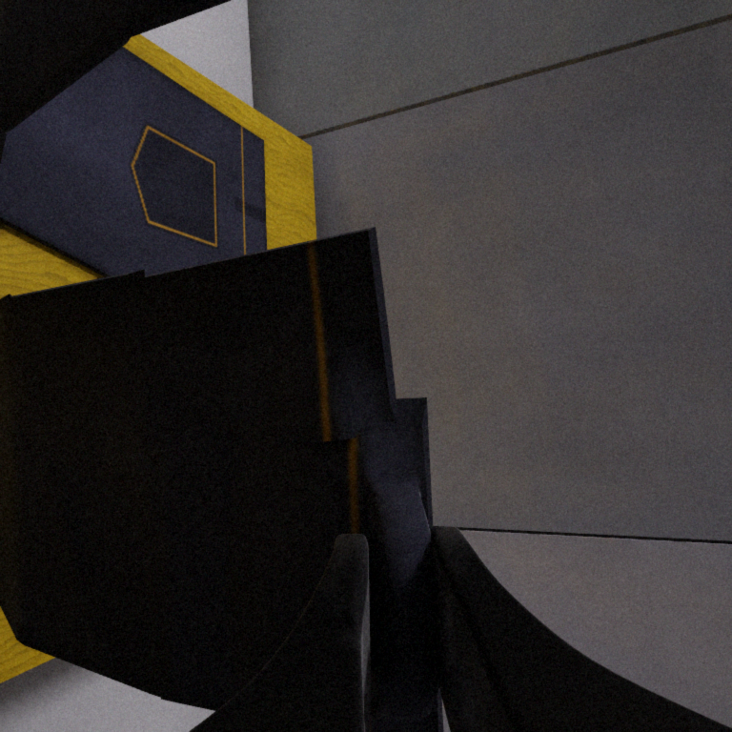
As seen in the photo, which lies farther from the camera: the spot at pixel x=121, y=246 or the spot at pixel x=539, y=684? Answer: The spot at pixel x=121, y=246.
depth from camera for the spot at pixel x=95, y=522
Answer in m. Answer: Around 0.181 m.
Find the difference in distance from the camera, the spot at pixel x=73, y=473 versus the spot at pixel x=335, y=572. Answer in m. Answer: Around 0.093 m.
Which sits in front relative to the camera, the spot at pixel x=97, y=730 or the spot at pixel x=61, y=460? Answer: The spot at pixel x=61, y=460.
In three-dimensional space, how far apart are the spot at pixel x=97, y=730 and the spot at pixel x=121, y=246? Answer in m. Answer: Around 0.334 m.
